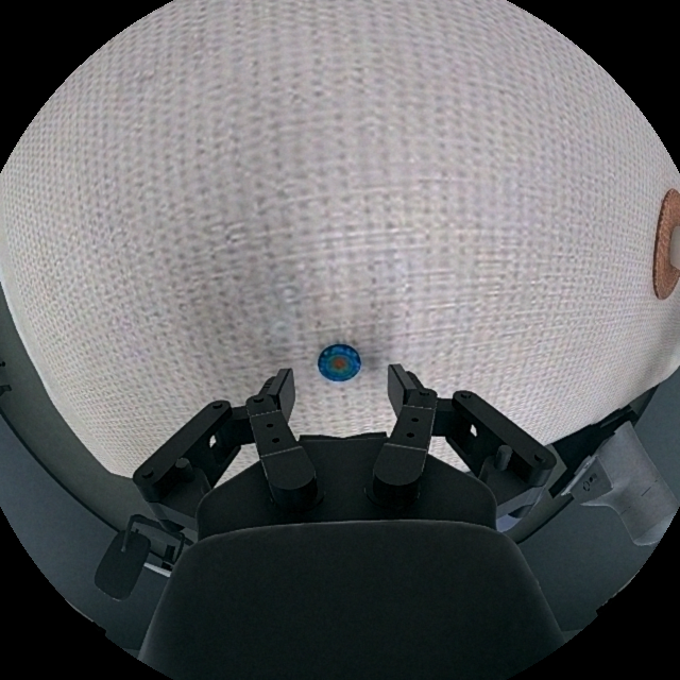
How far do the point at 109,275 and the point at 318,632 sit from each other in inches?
8.59

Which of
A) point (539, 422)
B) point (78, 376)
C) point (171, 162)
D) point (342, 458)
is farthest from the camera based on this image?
point (539, 422)

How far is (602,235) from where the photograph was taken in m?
0.128

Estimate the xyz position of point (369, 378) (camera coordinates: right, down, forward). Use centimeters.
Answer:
(2.1, 2.8, 18.5)

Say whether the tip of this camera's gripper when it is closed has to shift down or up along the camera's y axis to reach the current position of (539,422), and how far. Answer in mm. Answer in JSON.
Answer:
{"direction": "down", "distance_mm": 72}

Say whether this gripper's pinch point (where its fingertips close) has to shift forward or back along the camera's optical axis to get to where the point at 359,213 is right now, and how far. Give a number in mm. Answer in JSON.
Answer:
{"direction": "back", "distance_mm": 24}

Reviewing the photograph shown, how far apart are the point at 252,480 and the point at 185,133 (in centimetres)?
17.4

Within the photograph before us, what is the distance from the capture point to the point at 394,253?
0.465ft

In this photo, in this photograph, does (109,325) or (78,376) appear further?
(78,376)

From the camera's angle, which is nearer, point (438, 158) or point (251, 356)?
point (438, 158)

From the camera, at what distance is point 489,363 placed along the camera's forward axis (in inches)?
7.27

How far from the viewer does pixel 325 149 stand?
112 mm

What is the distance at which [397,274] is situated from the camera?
14.8 cm

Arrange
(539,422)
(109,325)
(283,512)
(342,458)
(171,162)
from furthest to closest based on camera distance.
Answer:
(539,422)
(109,325)
(171,162)
(342,458)
(283,512)

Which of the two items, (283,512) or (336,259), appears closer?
(283,512)

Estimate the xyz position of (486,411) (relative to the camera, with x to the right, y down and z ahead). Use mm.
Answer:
(58, 29, 90)

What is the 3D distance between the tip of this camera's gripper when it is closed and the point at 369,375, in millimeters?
36

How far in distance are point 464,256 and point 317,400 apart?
14.4 cm

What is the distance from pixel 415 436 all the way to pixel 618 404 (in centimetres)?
50.1

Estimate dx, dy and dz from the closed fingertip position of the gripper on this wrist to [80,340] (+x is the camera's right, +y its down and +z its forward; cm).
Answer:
(-24.3, -2.5, 0.3)

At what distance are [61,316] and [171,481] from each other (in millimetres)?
234

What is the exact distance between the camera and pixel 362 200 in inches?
4.98

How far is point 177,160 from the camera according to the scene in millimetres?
105

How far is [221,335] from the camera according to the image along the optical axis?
16.3 cm

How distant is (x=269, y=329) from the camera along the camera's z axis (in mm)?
162

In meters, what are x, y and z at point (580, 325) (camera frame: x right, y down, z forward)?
(0.227, -0.014, 0.171)
